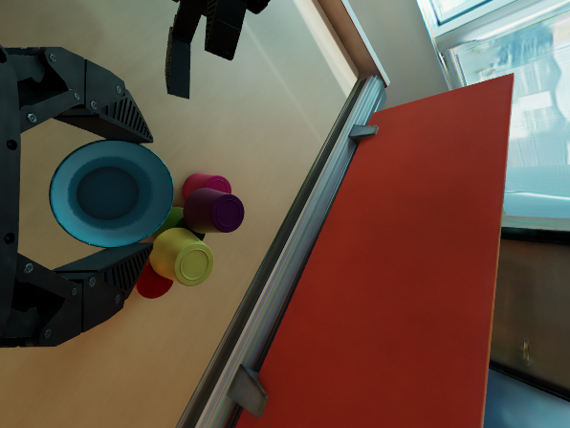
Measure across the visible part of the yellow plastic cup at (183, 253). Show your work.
Physical span ~ 6.8 cm
Opposite edges: (172, 280), (192, 233)
Apparent span = sqrt((192 - 172)**2 + (280 - 233)**2) = 51 px
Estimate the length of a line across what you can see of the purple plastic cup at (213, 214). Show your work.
Physical span ~ 6.5 cm
Opposite edges: (213, 189), (213, 232)
Apparent span = 232 - 189 = 43 px
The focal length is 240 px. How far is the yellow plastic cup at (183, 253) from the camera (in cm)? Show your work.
Depth = focal length * physical span / apparent span = 240 * 6.8 / 51 = 32.0 cm
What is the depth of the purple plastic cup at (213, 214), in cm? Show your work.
Depth = focal length * physical span / apparent span = 240 * 6.5 / 43 = 36.3 cm
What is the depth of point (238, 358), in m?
0.473
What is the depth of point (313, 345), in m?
0.427
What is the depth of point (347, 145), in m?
0.712
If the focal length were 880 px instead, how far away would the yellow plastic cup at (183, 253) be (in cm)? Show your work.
Depth = focal length * physical span / apparent span = 880 * 6.8 / 51 = 117.3 cm
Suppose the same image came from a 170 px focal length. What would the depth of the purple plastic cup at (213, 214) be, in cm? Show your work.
Depth = focal length * physical span / apparent span = 170 * 6.5 / 43 = 25.7 cm
